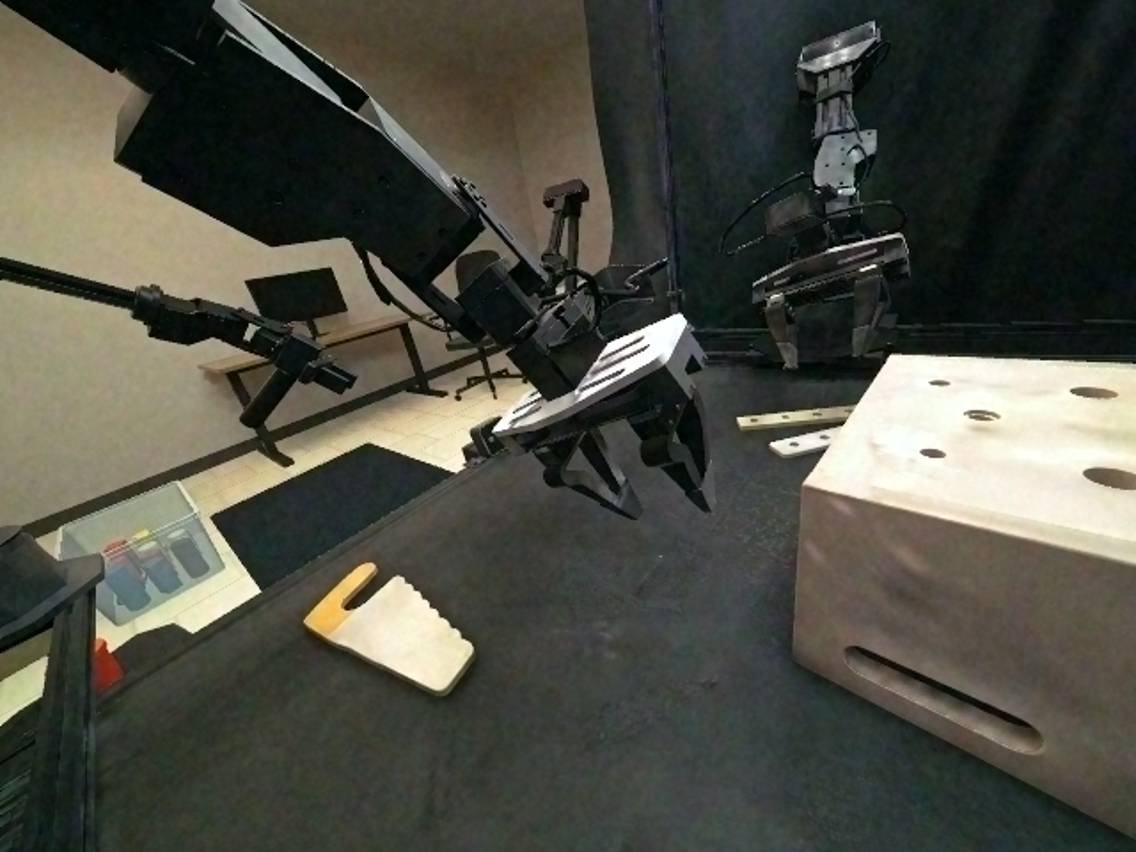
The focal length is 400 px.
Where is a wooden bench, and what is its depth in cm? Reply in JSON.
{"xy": [1014, 586], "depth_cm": 15.1}
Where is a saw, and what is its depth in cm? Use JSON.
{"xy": [398, 613], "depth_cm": 32.6}
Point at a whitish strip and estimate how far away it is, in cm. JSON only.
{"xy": [801, 448], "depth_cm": 43.8}
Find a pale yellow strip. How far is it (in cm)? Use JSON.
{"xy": [790, 418], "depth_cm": 50.4}
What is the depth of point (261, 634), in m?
0.34
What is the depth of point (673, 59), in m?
0.77
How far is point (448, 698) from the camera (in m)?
0.26
